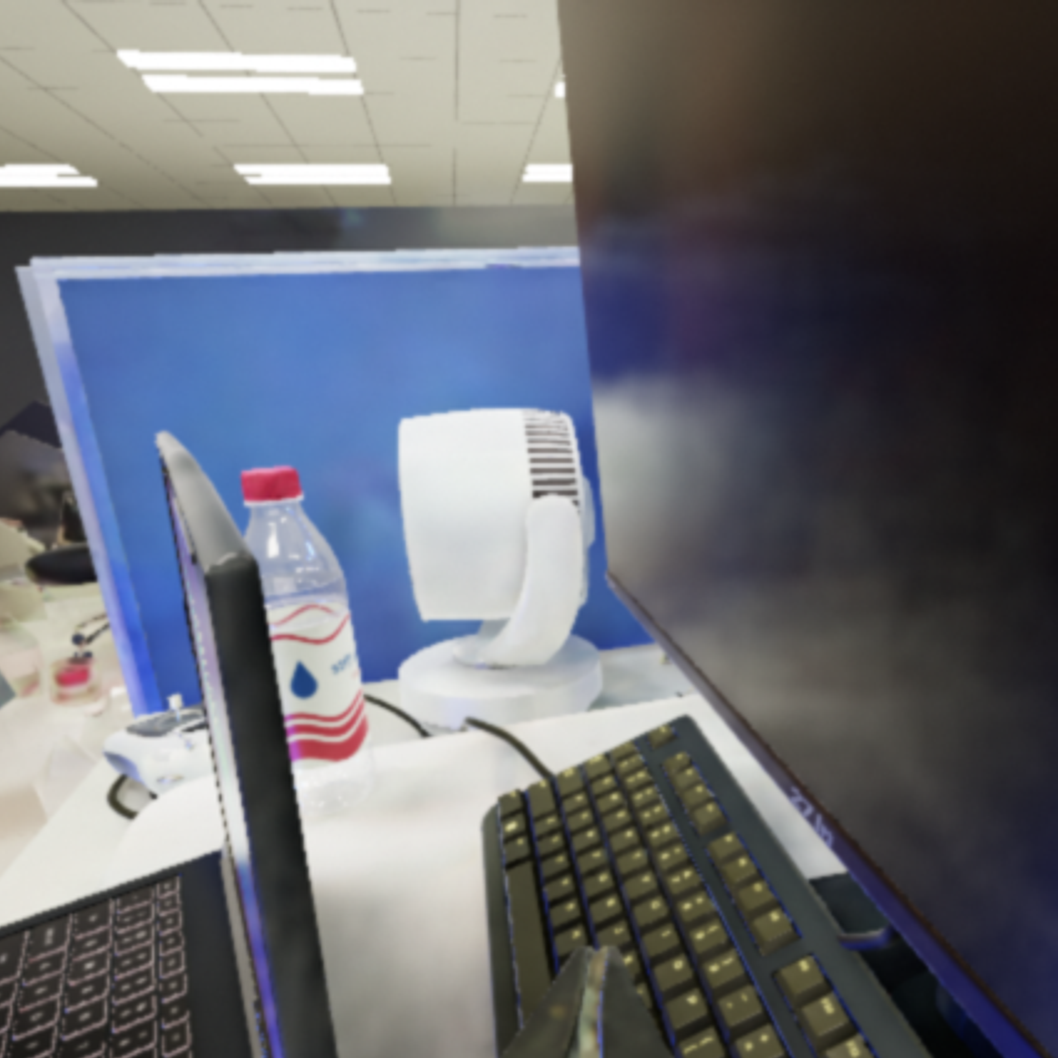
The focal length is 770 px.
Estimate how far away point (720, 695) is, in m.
0.31
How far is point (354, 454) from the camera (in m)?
0.82
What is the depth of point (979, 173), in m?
0.13
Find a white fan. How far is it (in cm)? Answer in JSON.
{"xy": [516, 538], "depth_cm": 66.0}
